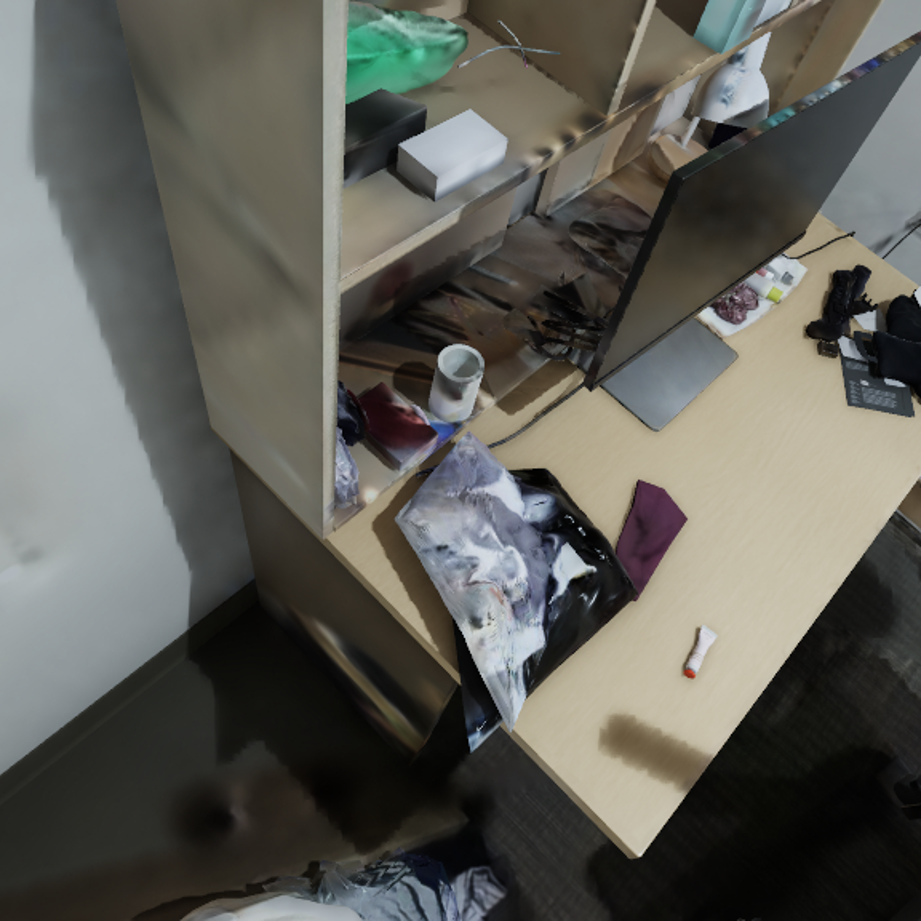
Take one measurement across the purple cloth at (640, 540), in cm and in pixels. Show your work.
Actual size ≈ 7.0 cm
Edges: (620, 534), (666, 549)
Size in pixels = sqrt((666 - 620)^2 + (549 - 534)^2) = 48 px
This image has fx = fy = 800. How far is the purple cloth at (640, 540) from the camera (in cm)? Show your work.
Distance from the camera = focal length * actual size / size in pixels = 800 * 7.0 / 48 = 116.7 cm
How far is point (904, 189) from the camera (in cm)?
221.5
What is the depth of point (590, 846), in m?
1.64
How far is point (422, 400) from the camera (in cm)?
119.0
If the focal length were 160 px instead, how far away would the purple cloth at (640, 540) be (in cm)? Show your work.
Distance from the camera = focal length * actual size / size in pixels = 160 * 7.0 / 48 = 23.3 cm
